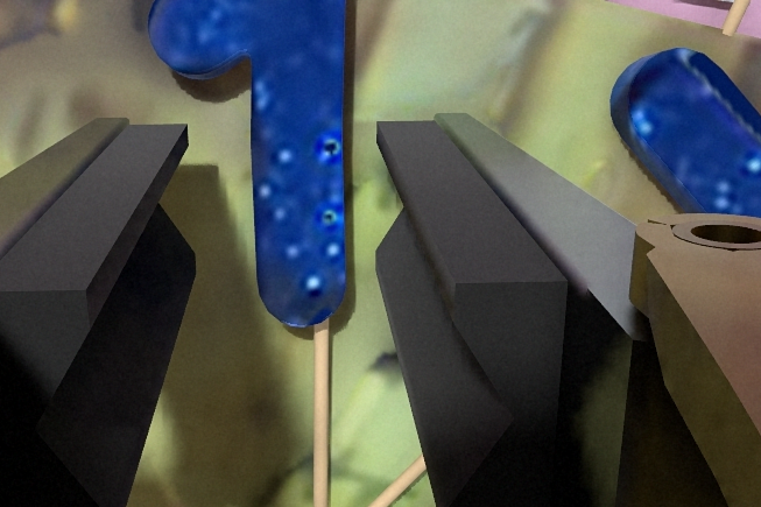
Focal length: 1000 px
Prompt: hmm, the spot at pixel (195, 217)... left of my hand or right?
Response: It's left for the spot at pixel (195, 217).

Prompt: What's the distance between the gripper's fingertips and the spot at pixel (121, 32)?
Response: About 3.4 cm from the spot at pixel (121, 32).

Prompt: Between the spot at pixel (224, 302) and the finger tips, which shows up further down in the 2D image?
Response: The spot at pixel (224, 302) is further down in the 2D image.

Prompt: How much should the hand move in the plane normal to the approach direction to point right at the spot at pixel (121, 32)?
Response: The gripper should go 2.2 cm to the left and 2.0 cm up.

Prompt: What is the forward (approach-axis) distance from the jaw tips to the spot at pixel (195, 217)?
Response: About 1.1 cm along the axis.

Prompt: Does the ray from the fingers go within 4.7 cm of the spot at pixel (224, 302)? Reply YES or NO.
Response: YES

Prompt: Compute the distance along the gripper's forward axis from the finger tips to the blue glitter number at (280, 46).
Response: The blue glitter number at (280, 46): 0.7 cm.

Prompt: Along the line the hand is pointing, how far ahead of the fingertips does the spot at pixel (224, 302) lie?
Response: Roughly 0.9 cm ahead of the tips.

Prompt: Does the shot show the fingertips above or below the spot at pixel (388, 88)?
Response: The fingertips appear below the spot at pixel (388, 88) in the shot.

